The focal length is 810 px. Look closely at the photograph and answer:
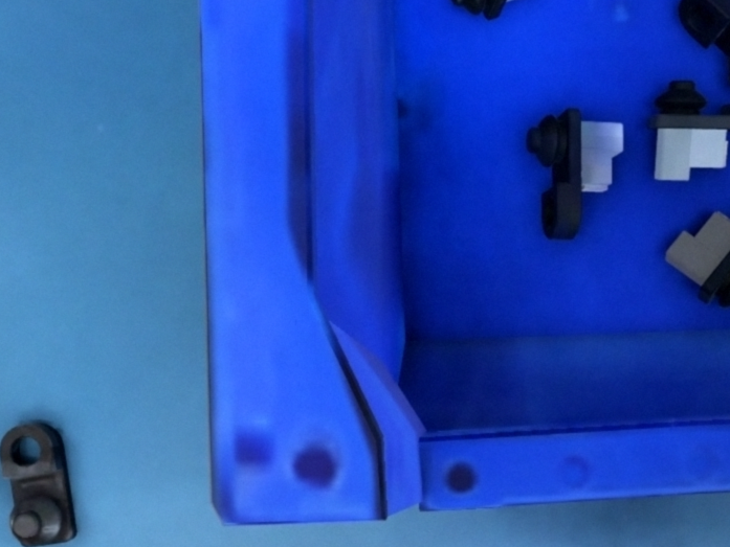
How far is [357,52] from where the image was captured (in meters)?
0.23

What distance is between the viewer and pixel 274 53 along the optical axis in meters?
0.14

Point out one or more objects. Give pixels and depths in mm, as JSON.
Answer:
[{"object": "black white component", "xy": [716, 266], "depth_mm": 276}]

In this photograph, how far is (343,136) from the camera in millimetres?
198

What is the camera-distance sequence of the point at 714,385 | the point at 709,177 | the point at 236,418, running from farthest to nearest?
the point at 709,177 → the point at 714,385 → the point at 236,418

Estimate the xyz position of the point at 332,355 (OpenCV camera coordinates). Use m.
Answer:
(-0.005, 0.013, 0.133)

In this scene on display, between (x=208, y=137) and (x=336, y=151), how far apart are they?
2.11 inches

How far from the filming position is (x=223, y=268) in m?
0.14

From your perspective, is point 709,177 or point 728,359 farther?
point 709,177

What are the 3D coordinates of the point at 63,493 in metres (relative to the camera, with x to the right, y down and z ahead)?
(-0.113, 0.084, 0.318)

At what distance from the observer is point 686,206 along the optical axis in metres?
0.29

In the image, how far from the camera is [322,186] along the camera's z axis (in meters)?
0.17

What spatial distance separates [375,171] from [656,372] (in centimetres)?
11.8

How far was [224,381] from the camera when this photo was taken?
0.444 feet

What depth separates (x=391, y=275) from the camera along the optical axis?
275 millimetres

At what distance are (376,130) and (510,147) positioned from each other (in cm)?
7.2

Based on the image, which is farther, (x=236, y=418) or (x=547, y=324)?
(x=547, y=324)

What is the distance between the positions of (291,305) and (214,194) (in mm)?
22
